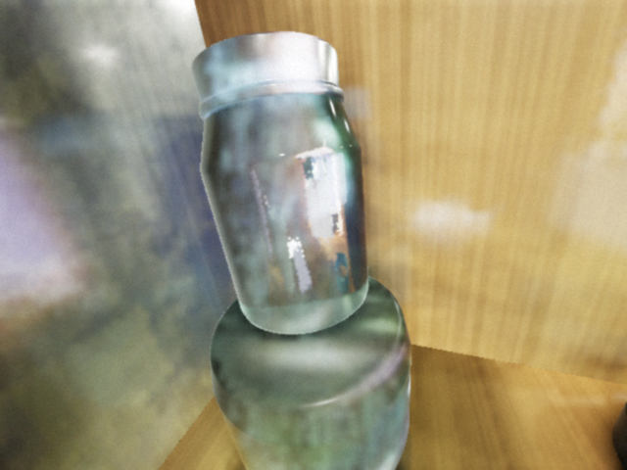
how far away is the jar at (246, 91) from the camera in this shot
Answer: Somewhere near 6.5 cm.
i need the depth for the spot at pixel (404, 153)
Answer: Roughly 11.5 cm.
I need the actual distance from the jar at (246, 91) to the spot at pixel (483, 180), not the on-screen one.
Answer: About 11.2 cm apart.
What's the distance between the spot at pixel (325, 36) and the spot at pixel (404, 153)?
Answer: Estimated: 7.0 cm.
Camera-to-spot at pixel (261, 466) range?
Answer: Around 8.0 cm.
